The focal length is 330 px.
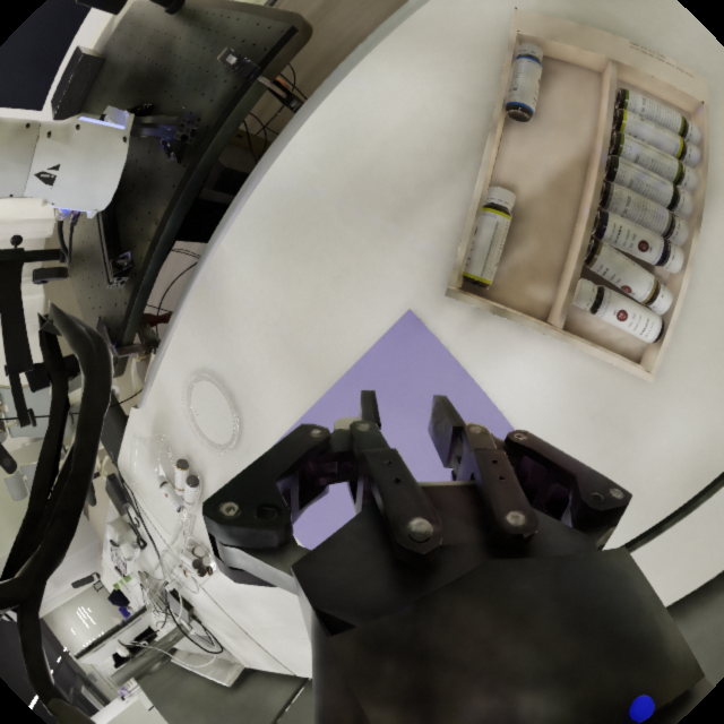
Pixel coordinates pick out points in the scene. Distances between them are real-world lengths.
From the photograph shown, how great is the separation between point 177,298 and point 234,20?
1.466 metres

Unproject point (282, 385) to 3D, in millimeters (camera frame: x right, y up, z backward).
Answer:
(-89, -26, -361)

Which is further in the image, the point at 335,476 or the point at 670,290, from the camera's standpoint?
the point at 670,290

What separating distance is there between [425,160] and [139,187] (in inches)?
16.68

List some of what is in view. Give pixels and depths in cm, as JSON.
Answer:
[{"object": "clear lid", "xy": [206, 421], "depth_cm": 43.6}, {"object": "white bottle", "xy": [647, 243], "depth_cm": 16.5}]

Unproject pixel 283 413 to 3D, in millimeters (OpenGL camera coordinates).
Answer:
(-90, -59, -369)

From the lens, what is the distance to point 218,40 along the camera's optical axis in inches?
10.68

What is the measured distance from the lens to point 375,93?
245 mm

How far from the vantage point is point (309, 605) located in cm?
5.6

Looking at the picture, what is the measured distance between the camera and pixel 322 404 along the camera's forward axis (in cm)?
34.0

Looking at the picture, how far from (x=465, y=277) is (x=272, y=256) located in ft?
0.670

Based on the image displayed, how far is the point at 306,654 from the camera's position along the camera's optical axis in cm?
52.7

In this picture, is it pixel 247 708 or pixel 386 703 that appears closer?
pixel 386 703

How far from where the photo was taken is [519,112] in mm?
187

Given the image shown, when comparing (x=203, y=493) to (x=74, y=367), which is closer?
(x=203, y=493)

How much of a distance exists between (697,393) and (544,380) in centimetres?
15.6

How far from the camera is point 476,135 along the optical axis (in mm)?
222

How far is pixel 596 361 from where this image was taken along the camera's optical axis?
8.77 inches
